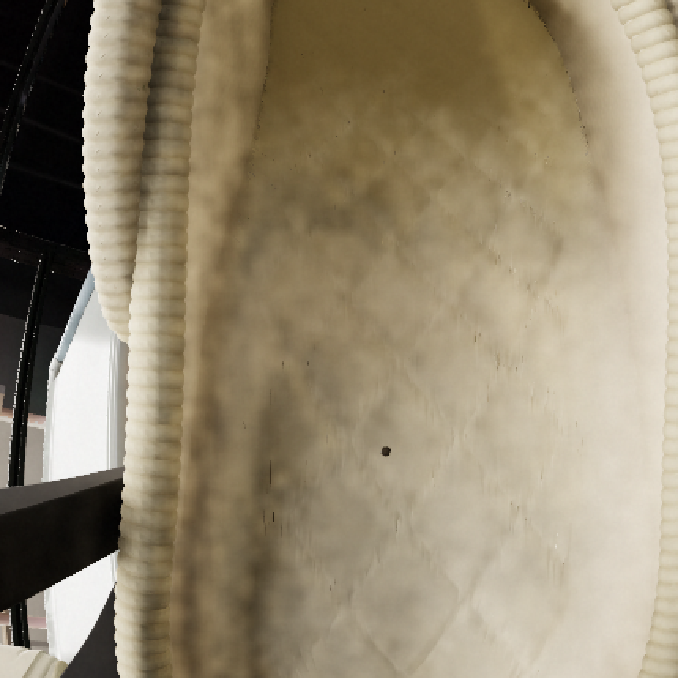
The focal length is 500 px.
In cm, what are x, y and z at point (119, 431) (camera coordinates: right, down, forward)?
(-9.8, 4.2, 20.4)

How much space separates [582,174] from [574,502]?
0.236 feet

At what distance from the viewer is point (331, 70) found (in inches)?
4.89

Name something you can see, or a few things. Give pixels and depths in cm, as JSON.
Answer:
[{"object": "beige clog", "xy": [317, 71], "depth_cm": 12.4}]

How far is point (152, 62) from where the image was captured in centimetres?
5.1

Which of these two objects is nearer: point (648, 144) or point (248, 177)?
point (648, 144)

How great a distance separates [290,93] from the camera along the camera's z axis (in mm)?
119

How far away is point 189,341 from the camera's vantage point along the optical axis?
0.07 meters

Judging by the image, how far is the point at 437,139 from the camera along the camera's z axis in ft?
0.36

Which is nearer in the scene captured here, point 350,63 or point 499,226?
point 499,226

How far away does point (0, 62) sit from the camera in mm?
979

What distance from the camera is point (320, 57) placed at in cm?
12.7

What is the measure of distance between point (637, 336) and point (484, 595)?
4.7 cm

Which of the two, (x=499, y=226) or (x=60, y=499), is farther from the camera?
(x=499, y=226)

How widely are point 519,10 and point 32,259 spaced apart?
154.1cm

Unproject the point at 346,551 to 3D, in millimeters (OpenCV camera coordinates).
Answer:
(1, 32, 70)

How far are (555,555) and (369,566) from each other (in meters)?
0.03

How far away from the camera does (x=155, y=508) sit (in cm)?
5.5
